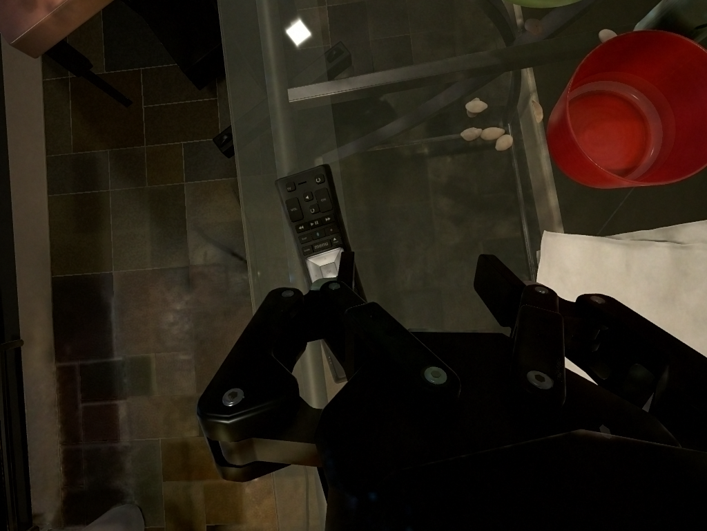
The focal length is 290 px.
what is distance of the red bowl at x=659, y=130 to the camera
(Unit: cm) Around 25 centimetres.
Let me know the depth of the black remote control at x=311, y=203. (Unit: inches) 10 inches from the camera.
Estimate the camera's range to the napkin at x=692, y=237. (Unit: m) About 0.25 metres from the camera.
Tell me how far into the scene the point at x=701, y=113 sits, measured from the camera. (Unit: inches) Estimated at 9 inches.
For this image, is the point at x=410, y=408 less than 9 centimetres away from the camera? Yes
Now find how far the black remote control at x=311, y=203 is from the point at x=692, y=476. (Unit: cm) Around 24 centimetres, point to point.
